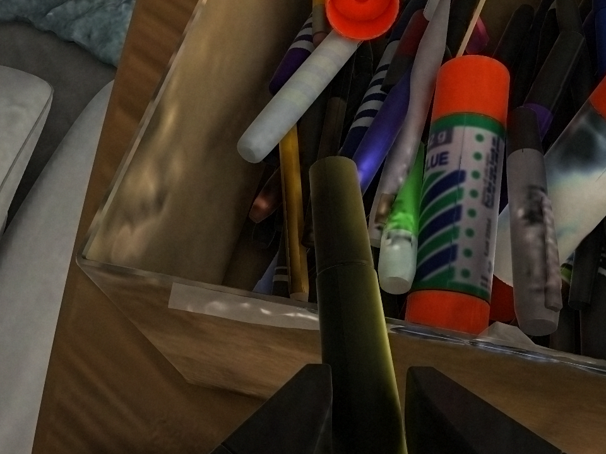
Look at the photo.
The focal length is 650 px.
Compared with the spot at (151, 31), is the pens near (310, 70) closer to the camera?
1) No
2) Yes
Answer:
2
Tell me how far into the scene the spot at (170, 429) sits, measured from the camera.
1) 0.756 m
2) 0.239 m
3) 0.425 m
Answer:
2
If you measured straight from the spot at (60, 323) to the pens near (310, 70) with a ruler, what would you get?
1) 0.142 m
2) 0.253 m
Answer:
1
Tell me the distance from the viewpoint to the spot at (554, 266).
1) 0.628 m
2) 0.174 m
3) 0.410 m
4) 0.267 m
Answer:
2
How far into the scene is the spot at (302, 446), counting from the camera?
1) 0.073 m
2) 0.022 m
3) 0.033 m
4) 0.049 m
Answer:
1
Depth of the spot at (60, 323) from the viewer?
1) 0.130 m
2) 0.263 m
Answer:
2
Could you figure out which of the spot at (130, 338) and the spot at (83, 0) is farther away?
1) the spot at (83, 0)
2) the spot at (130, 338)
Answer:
1
